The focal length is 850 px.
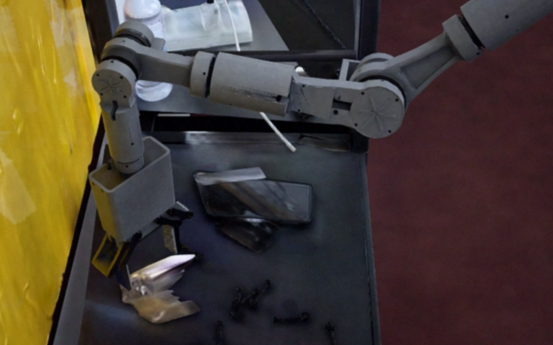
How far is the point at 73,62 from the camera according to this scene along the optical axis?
1.267 meters

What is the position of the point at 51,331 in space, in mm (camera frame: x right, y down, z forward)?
(-313, 222, 1186)

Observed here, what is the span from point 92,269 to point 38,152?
203 millimetres

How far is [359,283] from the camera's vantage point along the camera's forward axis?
3.883 feet

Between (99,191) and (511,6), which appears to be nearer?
(511,6)

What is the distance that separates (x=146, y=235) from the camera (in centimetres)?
109.9

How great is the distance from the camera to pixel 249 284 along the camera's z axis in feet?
3.889

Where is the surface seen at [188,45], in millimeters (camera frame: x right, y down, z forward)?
(-161, -232, 1545)

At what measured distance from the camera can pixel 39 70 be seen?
1.103m

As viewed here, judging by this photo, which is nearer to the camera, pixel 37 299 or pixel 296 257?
pixel 37 299

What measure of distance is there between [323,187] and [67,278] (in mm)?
409

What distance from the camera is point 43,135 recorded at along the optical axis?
1.122 m

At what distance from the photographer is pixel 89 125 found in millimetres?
1362

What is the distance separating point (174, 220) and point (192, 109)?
14.53 inches

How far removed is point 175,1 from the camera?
1.675 m

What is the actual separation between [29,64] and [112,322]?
1.177 ft

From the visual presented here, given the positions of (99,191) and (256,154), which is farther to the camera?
(256,154)
